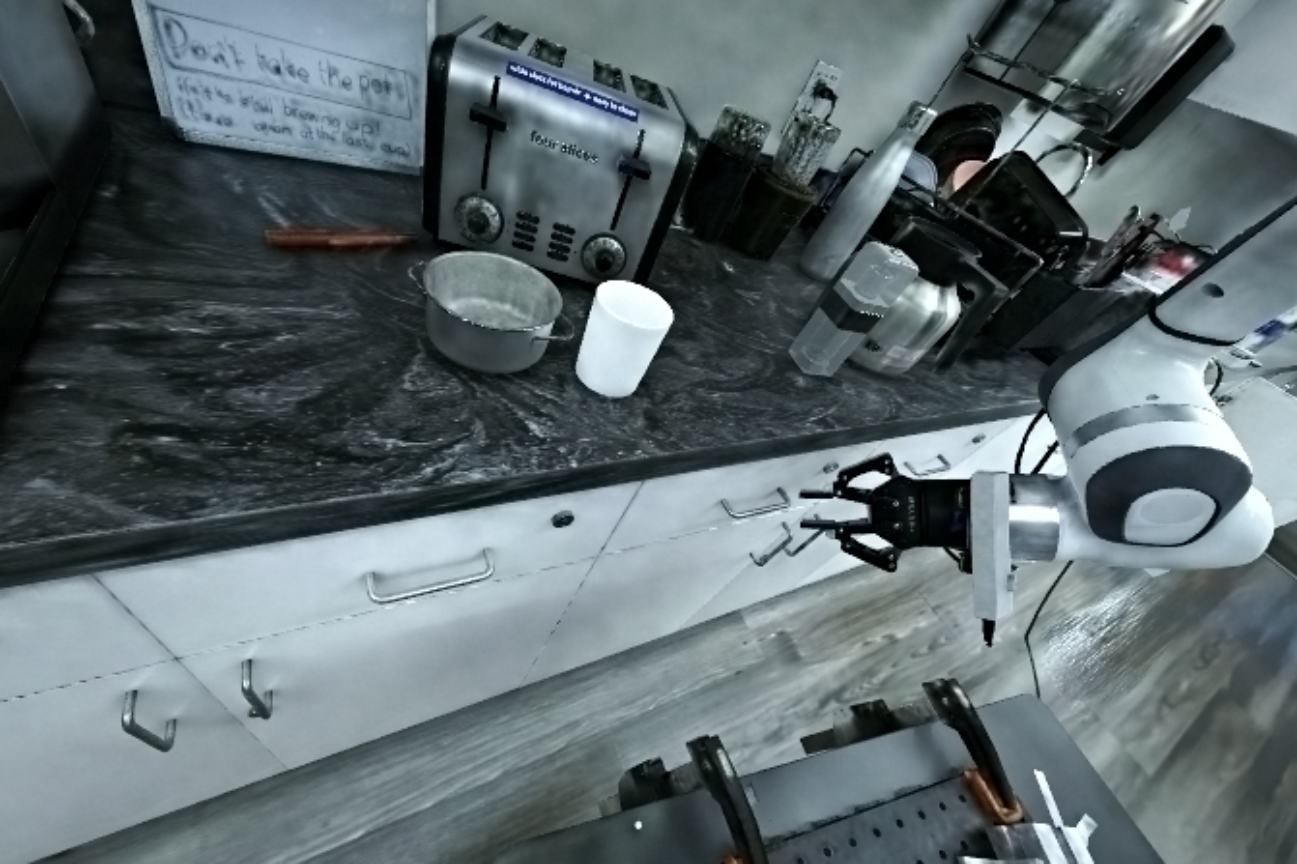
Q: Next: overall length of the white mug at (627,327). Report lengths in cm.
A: I'd say 10.7 cm.
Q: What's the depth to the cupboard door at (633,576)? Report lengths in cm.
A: Roughly 68.8 cm.
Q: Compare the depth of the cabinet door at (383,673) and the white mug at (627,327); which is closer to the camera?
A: Closer: the white mug
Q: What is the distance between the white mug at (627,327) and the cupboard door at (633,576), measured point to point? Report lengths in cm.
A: Estimated: 41.7 cm.
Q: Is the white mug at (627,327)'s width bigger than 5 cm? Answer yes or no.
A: Yes.
